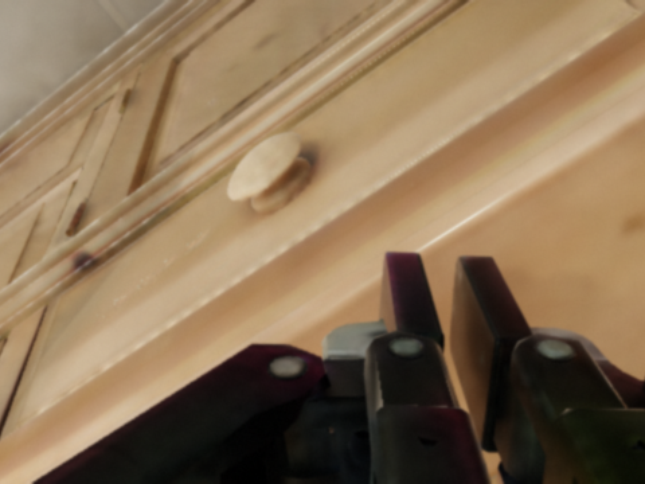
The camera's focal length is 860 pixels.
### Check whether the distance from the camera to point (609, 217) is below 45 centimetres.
Yes.

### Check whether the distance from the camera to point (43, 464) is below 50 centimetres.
Yes.

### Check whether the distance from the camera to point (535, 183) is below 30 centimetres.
Yes.

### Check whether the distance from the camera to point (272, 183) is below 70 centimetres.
Yes.

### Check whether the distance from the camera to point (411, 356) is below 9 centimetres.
No.

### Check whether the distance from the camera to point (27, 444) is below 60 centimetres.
Yes.

